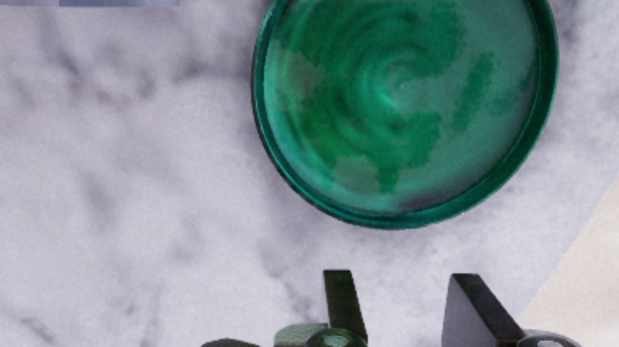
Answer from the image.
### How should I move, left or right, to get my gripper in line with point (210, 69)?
left

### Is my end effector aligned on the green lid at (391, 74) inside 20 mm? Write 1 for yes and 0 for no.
0

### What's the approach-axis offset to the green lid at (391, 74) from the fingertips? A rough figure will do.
5 cm

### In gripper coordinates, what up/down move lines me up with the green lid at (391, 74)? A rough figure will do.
up by 5 cm

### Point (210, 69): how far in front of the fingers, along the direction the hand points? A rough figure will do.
6 cm

